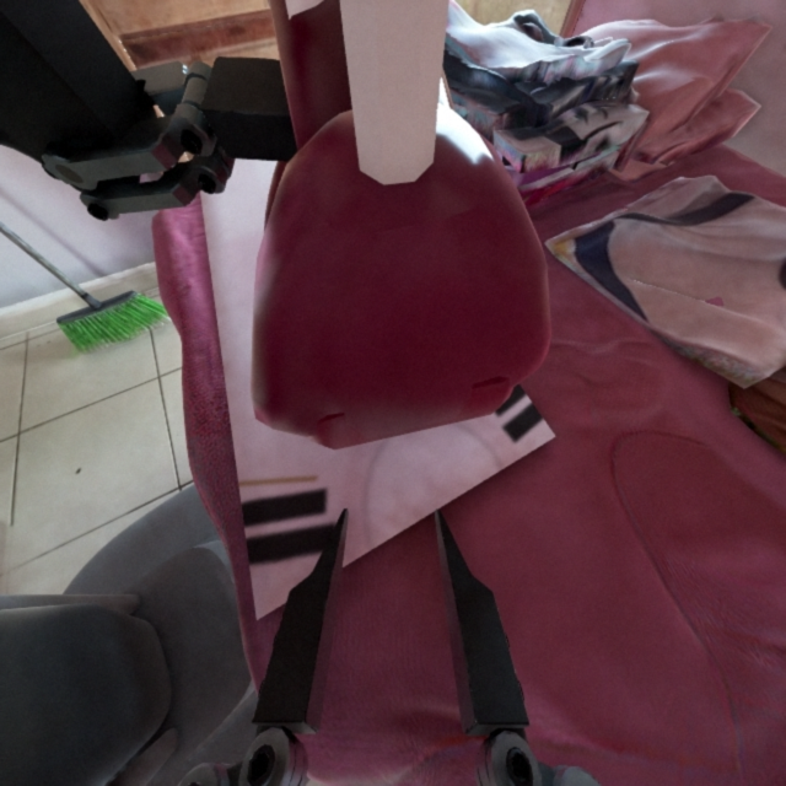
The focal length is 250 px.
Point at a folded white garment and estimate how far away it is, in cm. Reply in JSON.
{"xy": [468, 35], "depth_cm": 24.1}
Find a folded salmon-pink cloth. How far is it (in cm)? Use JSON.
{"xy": [683, 114], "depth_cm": 27.8}
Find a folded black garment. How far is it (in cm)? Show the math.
Pixel: (602, 85)
Edge pixels: (458, 81), (619, 97)
Size in the image = √((619 - 458)² + (97 - 81)²) = 162 px
Physical size ≈ 16.2 cm
Distance from the camera = focal length × physical size / size in the image = 250 × 16.2 / 162 = 25.0 cm
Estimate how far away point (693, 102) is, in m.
0.271
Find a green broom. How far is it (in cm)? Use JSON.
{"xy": [130, 319], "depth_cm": 100.7}
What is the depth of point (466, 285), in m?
0.046
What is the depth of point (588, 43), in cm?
25.3
